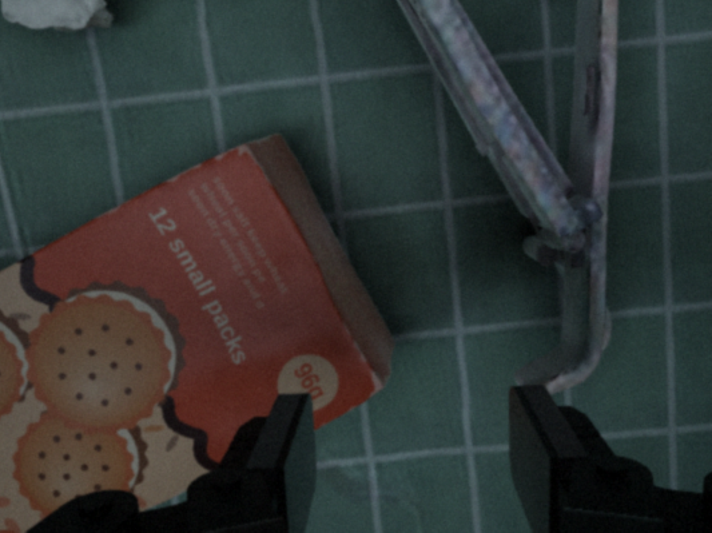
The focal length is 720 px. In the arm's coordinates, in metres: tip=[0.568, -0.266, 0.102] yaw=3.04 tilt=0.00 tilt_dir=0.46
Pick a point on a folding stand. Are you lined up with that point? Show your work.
Folding stand: pixel (545, 198)
Where the gripper would land: (403, 307)
Gap right in the image ~ 0.039 m
Gap up in the image ~ 0.045 m
Image right, in the arm's axes = (cos(yaw), sin(yaw)) = (cos(3.04), sin(3.04)) = (-0.995, 0.101)
Image up, in the arm's axes = (-sin(yaw), cos(yaw)) = (-0.101, -0.995)
Move = gap right * image right + gap up * image up = 0.039 * (-0.995, 0.101) + 0.045 * (-0.101, -0.995) = (-0.043, -0.041) m
New position = tip + move = (0.568, -0.266) + (-0.043, -0.041) = (0.525, -0.307) m
Length of the move = sqrt((-0.043)**2 + (-0.041)**2) = 0.059 m
Lined up (within 0.02 m)? 0.059 >= 0.02, so no
